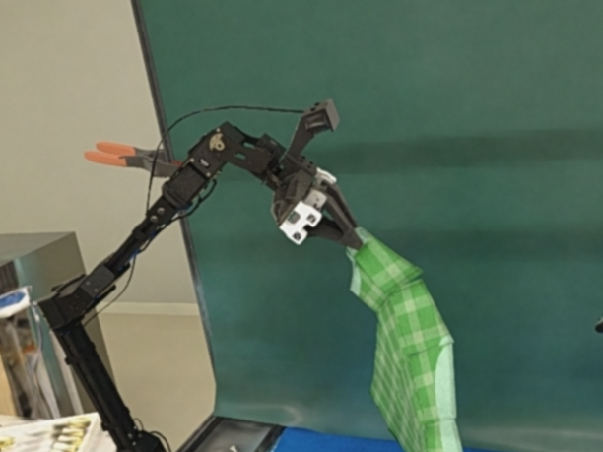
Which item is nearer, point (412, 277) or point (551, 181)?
point (412, 277)

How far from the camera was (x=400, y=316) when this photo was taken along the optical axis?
869 millimetres

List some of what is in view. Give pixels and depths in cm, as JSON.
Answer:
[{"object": "green cloth", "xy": [420, 397], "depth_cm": 83.8}]

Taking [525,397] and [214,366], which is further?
[214,366]

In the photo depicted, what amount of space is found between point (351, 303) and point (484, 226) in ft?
0.968

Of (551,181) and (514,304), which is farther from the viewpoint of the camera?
(514,304)

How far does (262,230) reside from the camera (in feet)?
4.272

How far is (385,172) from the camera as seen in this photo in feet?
3.822

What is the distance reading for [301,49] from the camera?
1158 millimetres

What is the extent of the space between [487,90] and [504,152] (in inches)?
4.01

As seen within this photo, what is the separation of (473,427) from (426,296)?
496 mm

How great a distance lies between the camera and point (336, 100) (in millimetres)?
1161

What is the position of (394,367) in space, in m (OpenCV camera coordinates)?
(0.131, 0.199, 0.947)

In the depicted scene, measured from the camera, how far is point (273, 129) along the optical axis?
1226 millimetres

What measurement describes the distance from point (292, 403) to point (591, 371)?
57.3cm

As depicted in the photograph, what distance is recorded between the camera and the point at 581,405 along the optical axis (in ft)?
3.774

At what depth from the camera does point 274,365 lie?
138.5 centimetres

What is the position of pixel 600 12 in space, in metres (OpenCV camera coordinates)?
(0.427, -0.304, 0.965)
